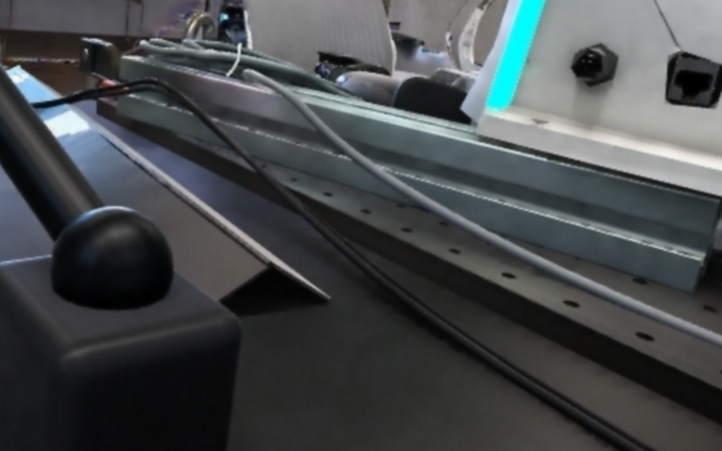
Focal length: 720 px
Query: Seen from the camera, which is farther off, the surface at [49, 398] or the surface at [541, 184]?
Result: surface at [541, 184]
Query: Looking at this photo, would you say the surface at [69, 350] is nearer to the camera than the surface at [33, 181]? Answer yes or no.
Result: Yes
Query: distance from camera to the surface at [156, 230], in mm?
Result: 155
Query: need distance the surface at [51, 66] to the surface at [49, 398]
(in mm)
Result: 964
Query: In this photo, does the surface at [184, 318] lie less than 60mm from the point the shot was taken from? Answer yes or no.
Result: No
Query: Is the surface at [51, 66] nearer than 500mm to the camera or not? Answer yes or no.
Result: No
